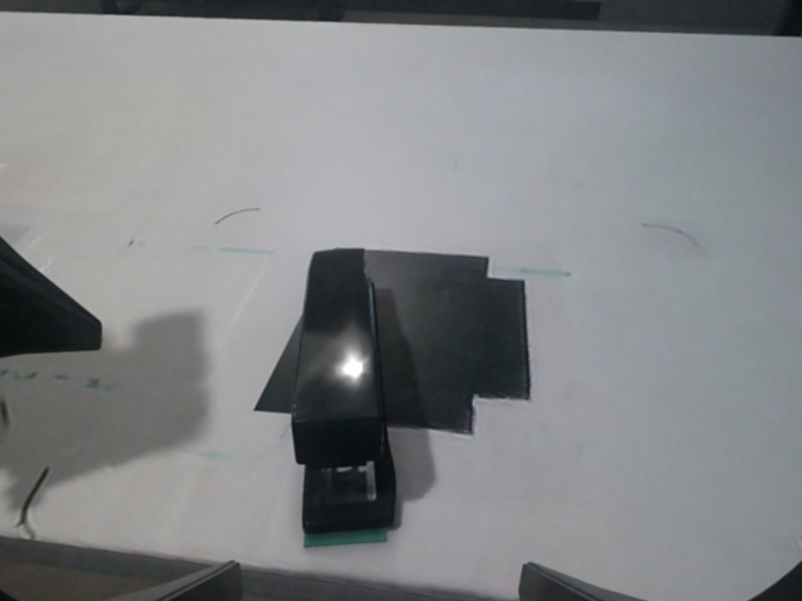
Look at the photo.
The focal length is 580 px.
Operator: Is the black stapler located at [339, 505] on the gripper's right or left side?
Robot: Going by the photo, left.
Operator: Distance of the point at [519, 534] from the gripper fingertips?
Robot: roughly 11.4 cm
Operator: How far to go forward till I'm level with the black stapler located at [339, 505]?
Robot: Something like 8.0 cm.
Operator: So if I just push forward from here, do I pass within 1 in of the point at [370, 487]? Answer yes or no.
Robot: No
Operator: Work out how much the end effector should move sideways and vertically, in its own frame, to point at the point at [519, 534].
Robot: The gripper should go 5.8 cm right and 6.5 cm down.
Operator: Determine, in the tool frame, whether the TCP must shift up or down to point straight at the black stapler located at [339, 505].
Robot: Move the gripper down.
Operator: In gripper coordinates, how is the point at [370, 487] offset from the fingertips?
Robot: The fingertips will meet the point at [370, 487] after a gripper-frame move of 0.6 cm left, 5.1 cm down and 8.7 cm forward.
